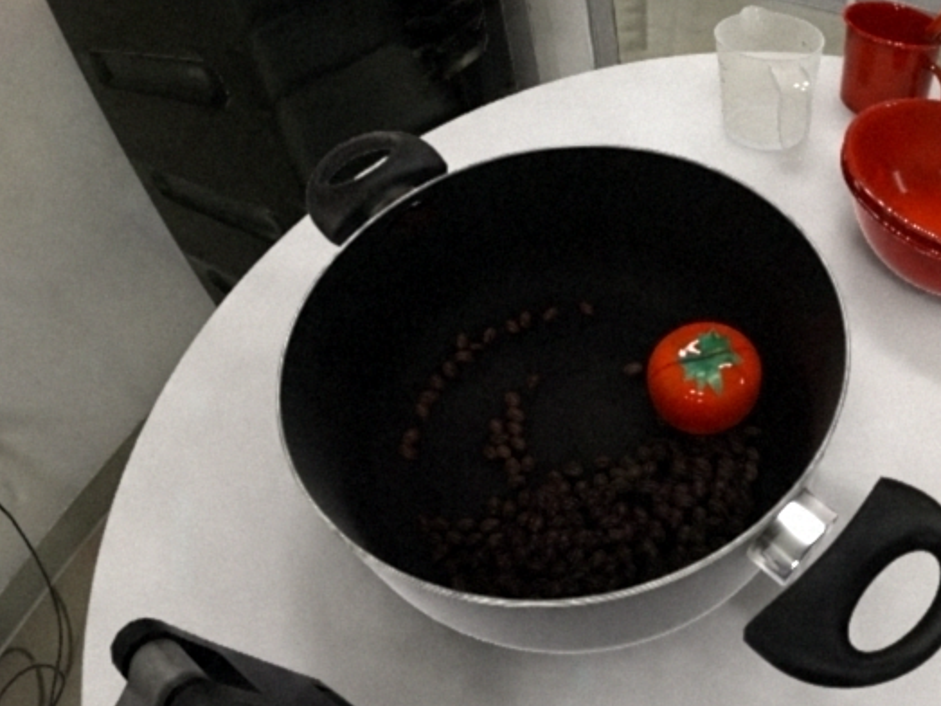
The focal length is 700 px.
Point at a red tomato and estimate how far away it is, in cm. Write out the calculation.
Pixel: (716, 393)
Edge pixels: (648, 378), (760, 378)
Size in pixels = 760 - 648 = 112 px
Actual size ~ 5.6 cm
Distance = focal length * actual size / size in pixels = 700 * 5.6 / 112 = 35.0 cm
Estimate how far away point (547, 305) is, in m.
0.424
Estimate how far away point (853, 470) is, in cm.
33.7
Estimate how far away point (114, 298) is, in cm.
114.0
